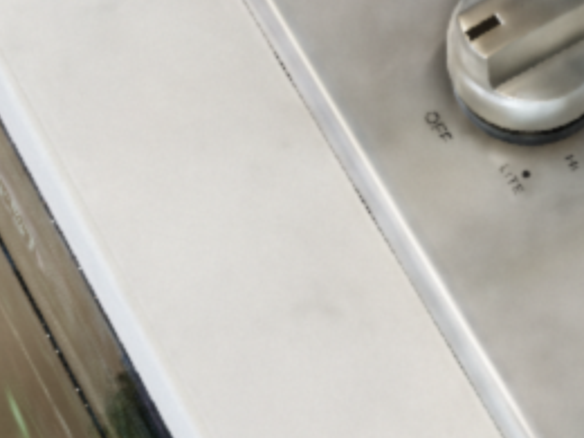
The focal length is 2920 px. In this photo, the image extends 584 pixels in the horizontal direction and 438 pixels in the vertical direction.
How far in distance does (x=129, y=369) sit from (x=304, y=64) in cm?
12.1

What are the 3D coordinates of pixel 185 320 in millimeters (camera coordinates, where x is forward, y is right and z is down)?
(748, -27, 26)

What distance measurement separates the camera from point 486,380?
28.95 inches

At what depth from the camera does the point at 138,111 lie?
0.78 m

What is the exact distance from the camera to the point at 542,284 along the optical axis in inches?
29.26

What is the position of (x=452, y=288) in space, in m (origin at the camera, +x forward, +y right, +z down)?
(0.745, 0.041, 0.018)

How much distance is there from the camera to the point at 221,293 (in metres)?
0.75

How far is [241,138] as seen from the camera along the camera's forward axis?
2.530ft

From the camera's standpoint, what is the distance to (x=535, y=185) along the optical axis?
2.475ft

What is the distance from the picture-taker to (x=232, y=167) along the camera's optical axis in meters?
0.77

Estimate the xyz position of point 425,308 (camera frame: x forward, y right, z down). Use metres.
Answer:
(0.749, 0.034, 0.023)

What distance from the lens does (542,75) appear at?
2.429 feet

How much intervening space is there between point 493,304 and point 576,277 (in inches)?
0.88

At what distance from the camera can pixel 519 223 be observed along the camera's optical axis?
0.75 metres
